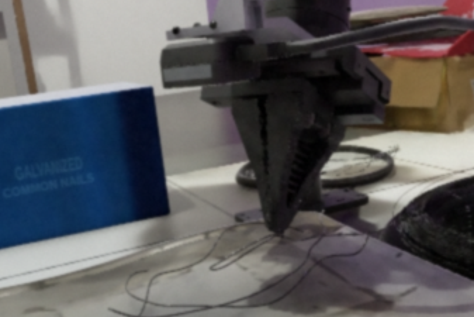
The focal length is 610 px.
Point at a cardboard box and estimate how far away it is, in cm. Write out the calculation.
Position in the image: (450, 106)
Opposite edges: (449, 56), (466, 129)
Apparent size = sqrt((466 - 449)**2 + (129 - 56)**2) = 75 px
Real size ~ 16.9 cm
Depth = focal length * real size / apparent size = 610 * 16.9 / 75 = 137.5 cm
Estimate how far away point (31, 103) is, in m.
0.906
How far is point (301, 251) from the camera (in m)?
0.403
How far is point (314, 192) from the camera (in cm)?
89.6
